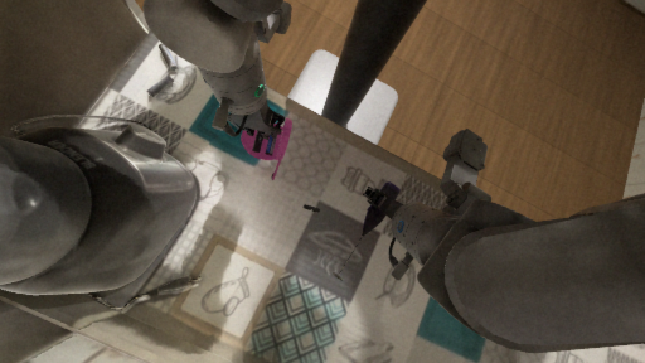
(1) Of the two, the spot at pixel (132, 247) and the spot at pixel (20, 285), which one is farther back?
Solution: The spot at pixel (132, 247)
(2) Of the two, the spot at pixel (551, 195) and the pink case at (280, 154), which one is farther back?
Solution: The spot at pixel (551, 195)
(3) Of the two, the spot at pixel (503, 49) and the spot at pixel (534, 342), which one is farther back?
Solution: The spot at pixel (503, 49)
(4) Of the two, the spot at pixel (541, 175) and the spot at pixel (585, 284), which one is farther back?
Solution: The spot at pixel (541, 175)
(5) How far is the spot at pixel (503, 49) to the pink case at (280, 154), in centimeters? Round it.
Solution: Approximately 198 cm
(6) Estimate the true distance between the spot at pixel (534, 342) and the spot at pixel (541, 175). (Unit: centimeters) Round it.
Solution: Approximately 190 cm
